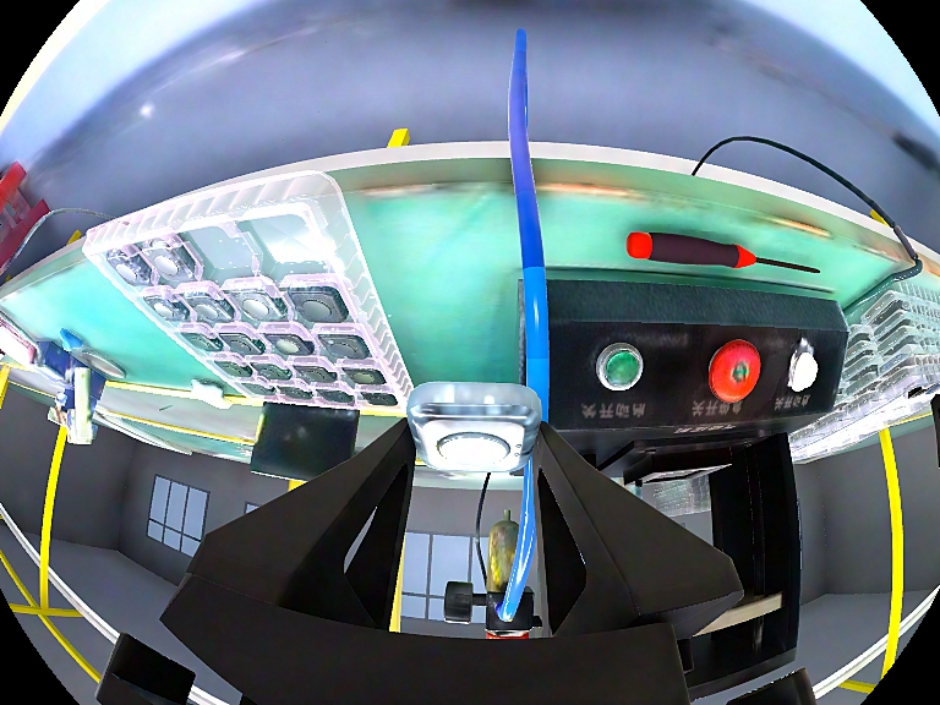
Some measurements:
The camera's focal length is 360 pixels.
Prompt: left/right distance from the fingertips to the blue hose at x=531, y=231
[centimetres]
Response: Right: 2.2 cm.

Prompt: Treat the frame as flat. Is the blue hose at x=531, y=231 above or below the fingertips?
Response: Above.

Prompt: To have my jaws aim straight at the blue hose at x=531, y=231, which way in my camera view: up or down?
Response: Up.

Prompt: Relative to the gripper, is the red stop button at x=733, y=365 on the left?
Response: No.

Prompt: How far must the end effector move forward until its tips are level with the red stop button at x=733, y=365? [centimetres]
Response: ~7.1 cm.

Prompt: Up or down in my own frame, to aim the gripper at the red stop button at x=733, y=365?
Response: Down.

